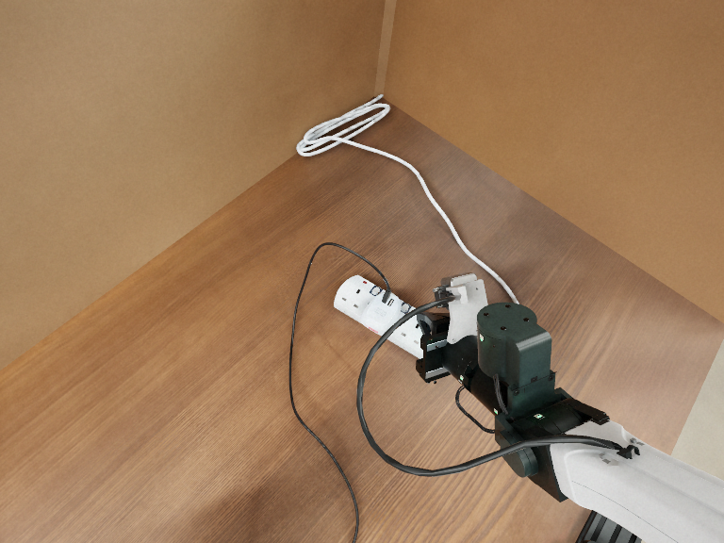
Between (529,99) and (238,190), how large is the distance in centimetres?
52.5

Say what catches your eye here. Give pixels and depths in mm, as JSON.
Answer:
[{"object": "white power cord", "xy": [356, 111], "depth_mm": 870}]

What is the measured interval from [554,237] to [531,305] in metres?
0.159

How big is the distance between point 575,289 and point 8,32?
31.93 inches

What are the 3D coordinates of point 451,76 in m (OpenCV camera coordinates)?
(0.163, -0.357, 0.770)

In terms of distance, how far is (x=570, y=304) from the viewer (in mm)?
719

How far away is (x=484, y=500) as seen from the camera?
22.40 inches

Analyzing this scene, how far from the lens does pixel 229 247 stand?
72.1 cm

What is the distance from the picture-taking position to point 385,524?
21.53 inches

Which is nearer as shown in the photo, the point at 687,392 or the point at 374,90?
the point at 687,392

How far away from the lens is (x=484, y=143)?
2.688ft

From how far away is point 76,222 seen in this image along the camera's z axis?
54.3cm

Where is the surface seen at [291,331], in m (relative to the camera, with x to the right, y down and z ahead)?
(-0.110, 0.094, 0.660)

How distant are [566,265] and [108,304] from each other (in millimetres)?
772

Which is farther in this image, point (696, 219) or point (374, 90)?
point (374, 90)

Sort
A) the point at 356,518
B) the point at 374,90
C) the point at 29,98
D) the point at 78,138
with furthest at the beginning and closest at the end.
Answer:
the point at 374,90 > the point at 356,518 > the point at 78,138 > the point at 29,98

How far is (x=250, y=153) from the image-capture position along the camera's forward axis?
72.2 cm

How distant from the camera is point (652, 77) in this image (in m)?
0.558
